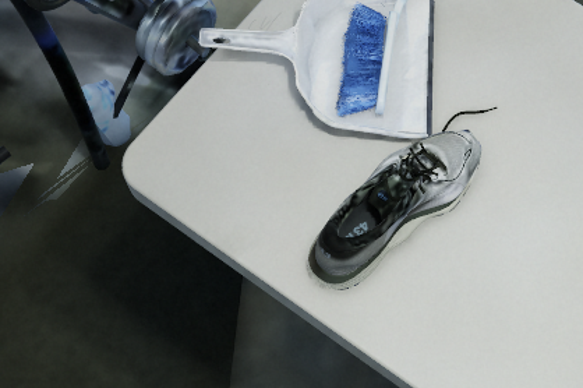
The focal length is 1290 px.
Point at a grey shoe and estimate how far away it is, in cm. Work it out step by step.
Location: (382, 208)
Endpoints: (309, 271), (476, 138)
Apparent size = sqrt((476 - 309)**2 + (271 - 138)**2) = 213 px
Actual size ~ 28.9 cm
Depth = focal length * actual size / apparent size = 1290 * 28.9 / 213 = 175.0 cm
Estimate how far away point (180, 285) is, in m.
2.590
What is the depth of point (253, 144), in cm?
181.2
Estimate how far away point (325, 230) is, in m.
1.646
